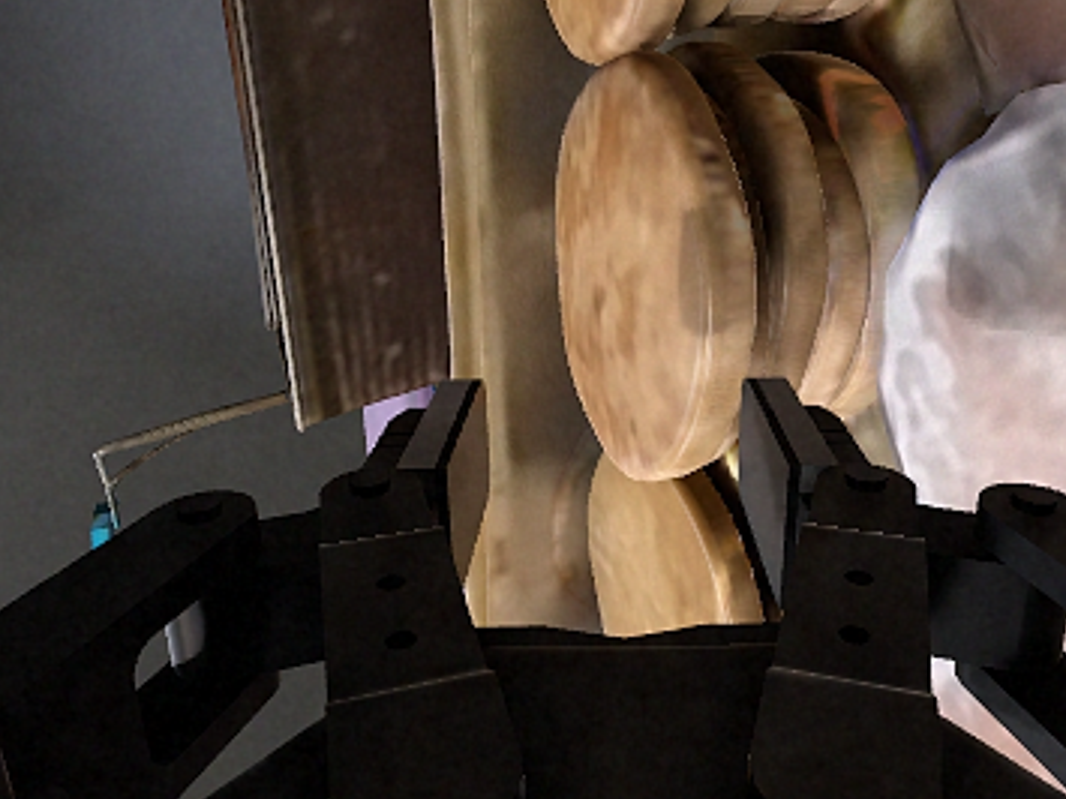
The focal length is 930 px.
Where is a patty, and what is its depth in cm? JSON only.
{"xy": [662, 178], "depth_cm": 19.2}
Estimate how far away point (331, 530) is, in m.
0.103
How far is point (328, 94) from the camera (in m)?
0.355
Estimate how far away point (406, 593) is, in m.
0.082
